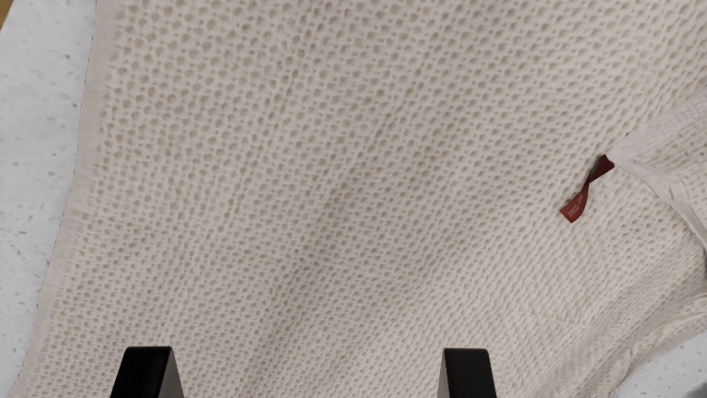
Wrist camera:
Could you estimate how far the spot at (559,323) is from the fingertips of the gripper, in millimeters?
~274 millimeters

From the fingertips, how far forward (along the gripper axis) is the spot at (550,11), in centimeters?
~16.8 centimeters

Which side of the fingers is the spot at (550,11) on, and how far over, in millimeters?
79 millimeters to the right

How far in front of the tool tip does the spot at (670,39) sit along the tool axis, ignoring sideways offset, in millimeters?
~173 millimeters

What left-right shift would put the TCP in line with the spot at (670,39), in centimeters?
12.8 centimeters to the right

